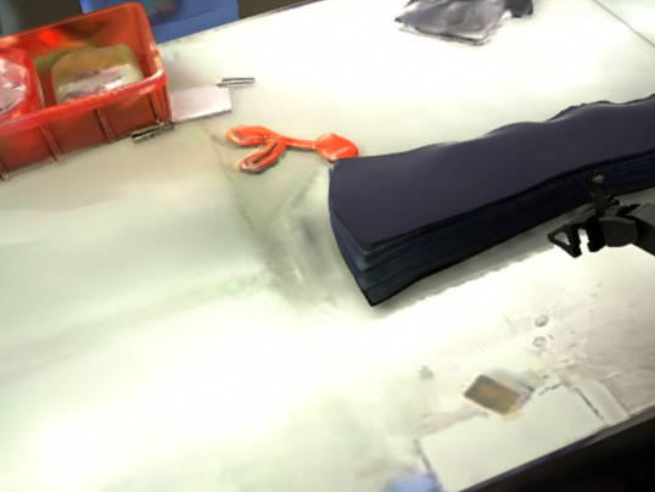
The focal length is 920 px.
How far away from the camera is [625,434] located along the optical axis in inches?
90.94

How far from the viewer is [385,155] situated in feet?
7.14

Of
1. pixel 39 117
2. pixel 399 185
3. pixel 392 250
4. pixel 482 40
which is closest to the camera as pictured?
pixel 392 250

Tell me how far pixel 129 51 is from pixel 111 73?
0.427 ft

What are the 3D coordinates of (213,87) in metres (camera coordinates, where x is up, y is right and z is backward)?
(0.438, -0.313, -2.557)

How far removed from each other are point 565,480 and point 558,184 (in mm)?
793

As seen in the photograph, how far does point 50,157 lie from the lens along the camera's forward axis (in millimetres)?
2406

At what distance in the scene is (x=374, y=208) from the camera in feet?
6.34

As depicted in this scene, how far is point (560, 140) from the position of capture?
2017 mm

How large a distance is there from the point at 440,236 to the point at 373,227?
138 millimetres

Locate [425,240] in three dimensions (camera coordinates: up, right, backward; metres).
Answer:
(0.011, 0.199, -1.867)

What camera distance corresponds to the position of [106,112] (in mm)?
2375

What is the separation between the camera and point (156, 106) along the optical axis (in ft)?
7.89

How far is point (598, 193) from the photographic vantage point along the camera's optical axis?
5.420 feet

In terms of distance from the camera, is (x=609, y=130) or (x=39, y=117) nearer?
(x=609, y=130)

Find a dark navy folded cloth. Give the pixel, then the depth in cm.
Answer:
[435,173], 199.4 cm

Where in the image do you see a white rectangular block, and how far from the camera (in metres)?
(186, 105), 2.509 metres

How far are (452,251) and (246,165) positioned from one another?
62.1 centimetres

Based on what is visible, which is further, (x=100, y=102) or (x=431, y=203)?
(x=100, y=102)
